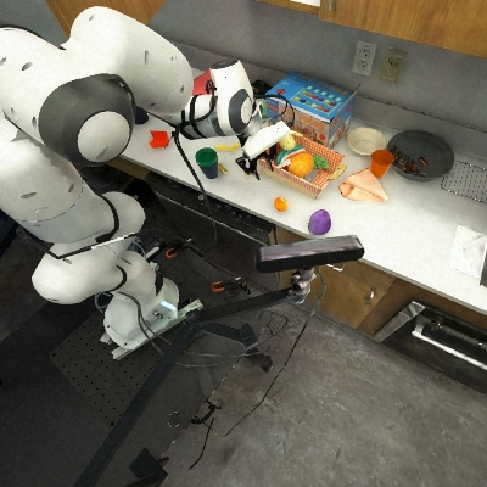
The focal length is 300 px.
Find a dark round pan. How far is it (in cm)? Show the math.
Pixel: (425, 145)
Edges: (387, 145), (452, 167)
Apparent size = √((452 - 387)² + (167 - 145)²) = 69 px
Physical size ≈ 25.5 cm
Depth = focal length · physical size / apparent size = 300 · 25.5 / 69 = 110.9 cm
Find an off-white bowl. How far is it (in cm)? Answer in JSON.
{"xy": [370, 140], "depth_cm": 123.0}
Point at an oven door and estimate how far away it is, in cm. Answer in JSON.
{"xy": [436, 350], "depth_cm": 126.4}
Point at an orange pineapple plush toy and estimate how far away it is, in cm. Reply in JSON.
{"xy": [300, 162], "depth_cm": 105.1}
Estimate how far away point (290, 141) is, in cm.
104.3
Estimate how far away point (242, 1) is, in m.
1.153
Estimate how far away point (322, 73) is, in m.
1.231
